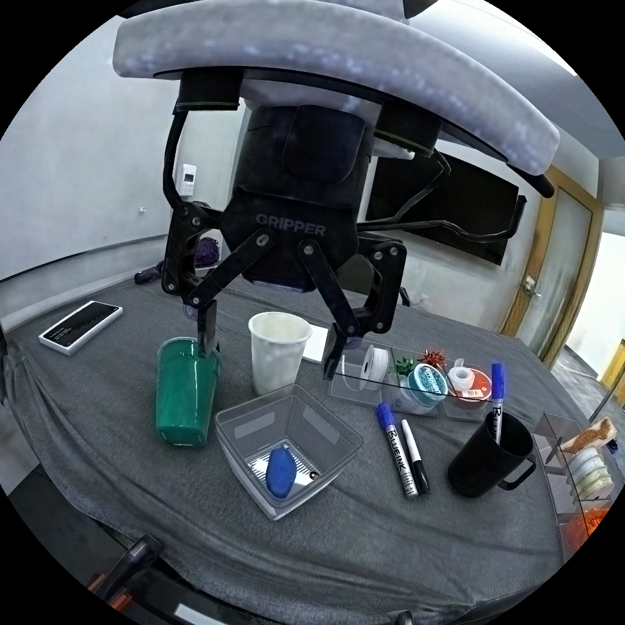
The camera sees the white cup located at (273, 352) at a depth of 30.3 cm.
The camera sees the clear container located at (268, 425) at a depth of 24.7 cm.
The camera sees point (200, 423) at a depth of 22.7 cm.
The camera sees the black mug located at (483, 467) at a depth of 19.7 cm.
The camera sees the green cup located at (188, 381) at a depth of 25.2 cm.
